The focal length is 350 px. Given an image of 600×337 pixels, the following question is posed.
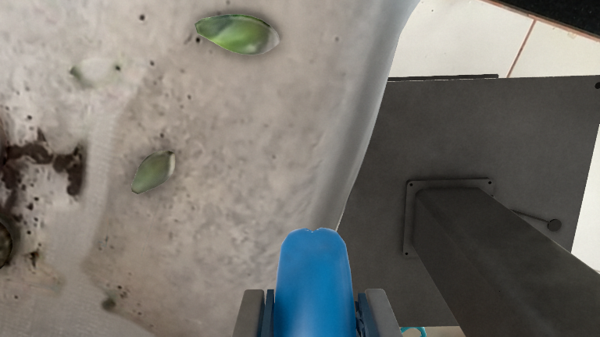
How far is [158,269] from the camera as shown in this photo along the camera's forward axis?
0.646ft

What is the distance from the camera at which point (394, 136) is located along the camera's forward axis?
700 mm

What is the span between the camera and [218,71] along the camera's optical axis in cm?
16.3

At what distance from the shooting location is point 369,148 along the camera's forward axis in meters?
0.71

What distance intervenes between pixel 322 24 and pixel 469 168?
2.159 ft

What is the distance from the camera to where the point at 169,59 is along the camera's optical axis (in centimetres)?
16.2

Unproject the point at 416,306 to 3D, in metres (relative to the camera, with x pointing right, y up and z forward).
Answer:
(0.270, -0.322, 0.818)

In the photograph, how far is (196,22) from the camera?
6.09 inches

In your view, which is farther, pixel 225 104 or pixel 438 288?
pixel 438 288

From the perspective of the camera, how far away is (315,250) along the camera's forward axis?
0.310 ft

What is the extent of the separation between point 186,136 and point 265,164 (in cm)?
4.1

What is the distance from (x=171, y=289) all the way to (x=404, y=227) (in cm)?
62.3

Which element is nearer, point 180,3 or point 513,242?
point 180,3

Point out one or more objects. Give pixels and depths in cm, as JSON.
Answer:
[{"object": "plump loose leaf", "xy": [244, 39], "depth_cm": 15.3}]

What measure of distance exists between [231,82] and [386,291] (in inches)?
29.67

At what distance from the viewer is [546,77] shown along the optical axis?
664 millimetres

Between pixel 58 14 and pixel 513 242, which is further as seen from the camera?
pixel 513 242

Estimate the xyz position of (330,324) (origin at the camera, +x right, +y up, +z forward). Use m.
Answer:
(0.009, -0.043, 0.098)
